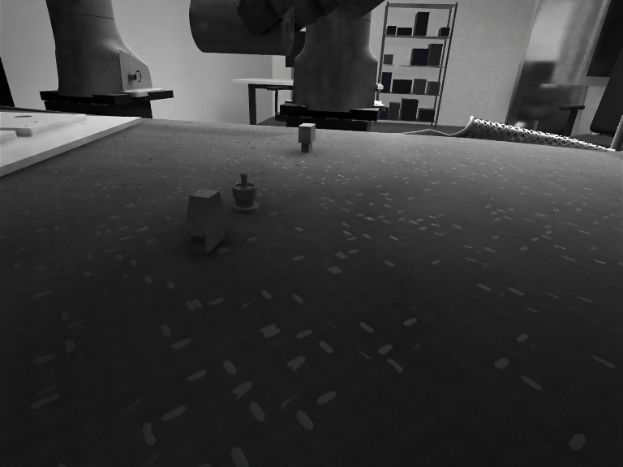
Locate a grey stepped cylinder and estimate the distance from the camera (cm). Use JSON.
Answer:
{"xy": [241, 194], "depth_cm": 20.0}

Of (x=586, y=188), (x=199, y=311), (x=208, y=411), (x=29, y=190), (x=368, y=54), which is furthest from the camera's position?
(x=368, y=54)

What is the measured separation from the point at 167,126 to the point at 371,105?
348 millimetres

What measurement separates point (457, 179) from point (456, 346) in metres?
0.203

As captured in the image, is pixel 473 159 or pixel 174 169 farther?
pixel 473 159

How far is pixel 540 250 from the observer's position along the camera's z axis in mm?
174

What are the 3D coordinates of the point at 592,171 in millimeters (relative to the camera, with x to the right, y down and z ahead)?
(256, -56, 327)

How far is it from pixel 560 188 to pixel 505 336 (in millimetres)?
214

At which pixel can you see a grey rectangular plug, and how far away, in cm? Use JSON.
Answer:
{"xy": [307, 137], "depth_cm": 34.6}

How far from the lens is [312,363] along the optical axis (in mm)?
103

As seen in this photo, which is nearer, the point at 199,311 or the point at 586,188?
the point at 199,311

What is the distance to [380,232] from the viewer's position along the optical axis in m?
0.187

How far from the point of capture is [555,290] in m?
0.142

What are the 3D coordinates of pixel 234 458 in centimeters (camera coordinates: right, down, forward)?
(-1.6, 4.8, 7.7)

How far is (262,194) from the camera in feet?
0.772

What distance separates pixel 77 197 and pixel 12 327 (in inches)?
5.24

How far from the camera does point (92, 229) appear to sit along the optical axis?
0.597 feet

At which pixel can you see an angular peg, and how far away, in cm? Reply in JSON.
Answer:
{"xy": [204, 238], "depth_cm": 15.7}

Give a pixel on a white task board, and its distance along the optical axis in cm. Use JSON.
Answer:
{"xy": [50, 131], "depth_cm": 37.8}

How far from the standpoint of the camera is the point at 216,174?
0.277 meters

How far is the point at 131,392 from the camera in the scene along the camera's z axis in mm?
92
